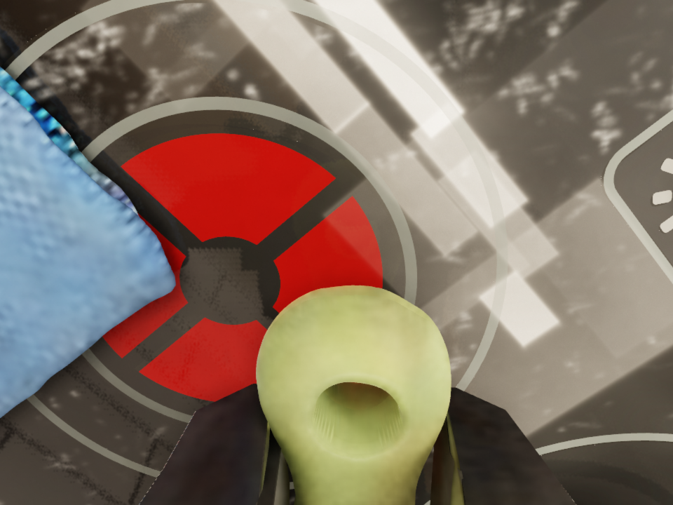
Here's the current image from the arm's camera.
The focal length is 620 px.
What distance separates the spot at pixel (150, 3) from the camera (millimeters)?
86 millimetres.
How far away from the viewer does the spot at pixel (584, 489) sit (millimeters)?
122 millimetres.
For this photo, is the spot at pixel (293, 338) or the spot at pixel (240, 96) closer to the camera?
The spot at pixel (293, 338).
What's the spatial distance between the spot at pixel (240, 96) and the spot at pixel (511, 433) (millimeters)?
59 millimetres.
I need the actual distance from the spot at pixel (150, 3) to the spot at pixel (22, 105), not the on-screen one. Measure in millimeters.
23 millimetres.
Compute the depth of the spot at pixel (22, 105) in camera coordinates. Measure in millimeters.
87 millimetres.
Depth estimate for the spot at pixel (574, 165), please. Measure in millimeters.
94 millimetres.
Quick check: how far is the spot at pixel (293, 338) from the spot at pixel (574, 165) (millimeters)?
53 millimetres.
